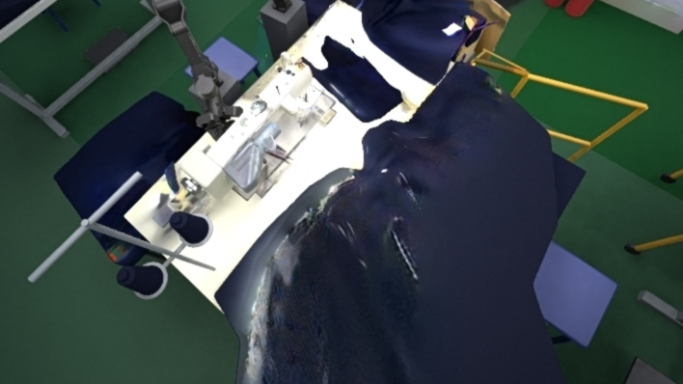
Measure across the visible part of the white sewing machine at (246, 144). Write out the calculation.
Real span ~ 49.7 cm
Endpoints: (205, 190), (312, 75)
Span in the image = sqrt((312 - 205)**2 + (190 - 75)**2) = 157 px
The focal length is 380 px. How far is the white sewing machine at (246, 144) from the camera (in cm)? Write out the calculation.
Distance from the camera = focal length * real span / span in the image = 380 * 49.7 / 157 = 120.3 cm
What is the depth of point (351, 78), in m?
1.427
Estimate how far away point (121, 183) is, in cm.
151.4
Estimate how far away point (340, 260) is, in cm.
109.2
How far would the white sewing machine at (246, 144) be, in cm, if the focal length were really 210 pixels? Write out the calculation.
Distance from the camera = focal length * real span / span in the image = 210 * 49.7 / 157 = 66.5 cm
